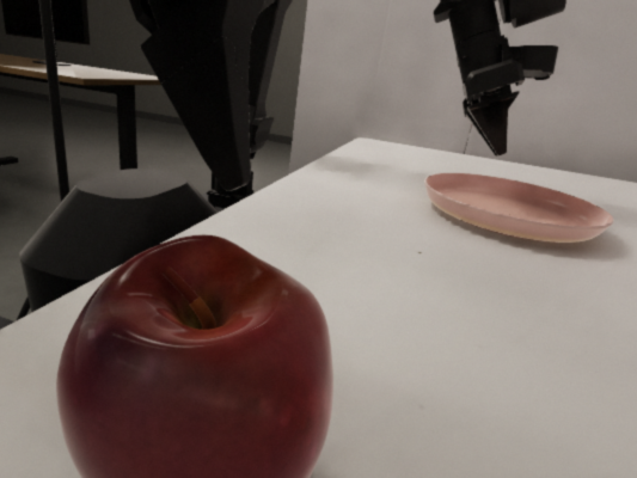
measured depth of the red apple @ (240, 392): 9 centimeters.
range to the pink plate @ (531, 204): 56 centimeters.
true distance the point at (206, 325) to the pink plate @ (531, 204): 55 centimeters.
range to the point at (206, 325): 11 centimeters.
